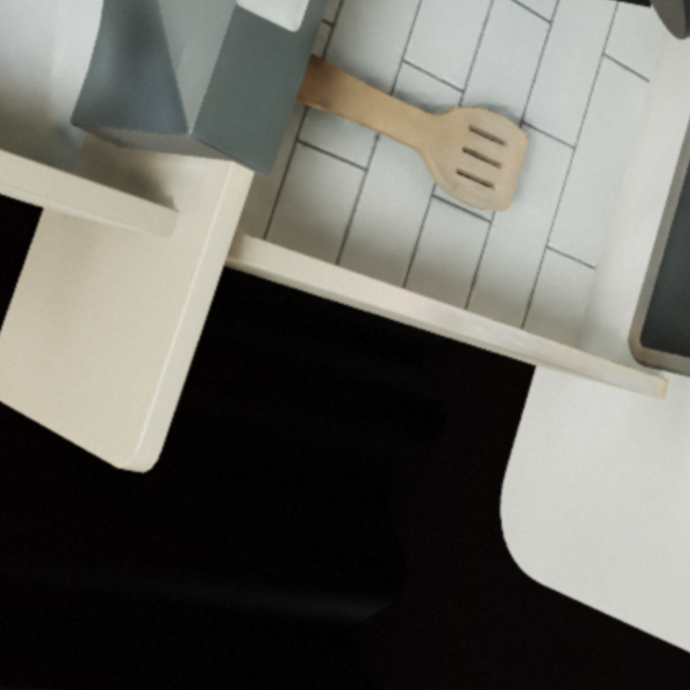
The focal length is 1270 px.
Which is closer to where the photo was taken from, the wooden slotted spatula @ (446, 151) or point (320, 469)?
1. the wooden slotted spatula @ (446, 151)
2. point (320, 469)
1
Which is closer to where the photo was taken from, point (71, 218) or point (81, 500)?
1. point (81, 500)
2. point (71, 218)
2
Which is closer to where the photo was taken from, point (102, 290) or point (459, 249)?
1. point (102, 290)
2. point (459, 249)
1
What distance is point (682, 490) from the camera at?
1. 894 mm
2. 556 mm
2
